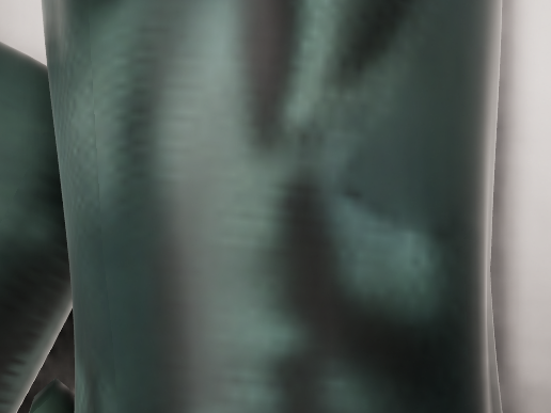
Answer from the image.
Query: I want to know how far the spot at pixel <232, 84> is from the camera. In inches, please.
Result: 3.4 in
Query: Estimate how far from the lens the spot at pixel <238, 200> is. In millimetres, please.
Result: 84 mm
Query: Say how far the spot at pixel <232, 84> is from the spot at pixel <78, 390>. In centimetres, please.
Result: 4.0 cm
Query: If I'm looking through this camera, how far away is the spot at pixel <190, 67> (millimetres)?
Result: 87 mm
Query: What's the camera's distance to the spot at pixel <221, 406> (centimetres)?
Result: 8.3 cm
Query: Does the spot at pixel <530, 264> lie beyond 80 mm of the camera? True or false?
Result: true
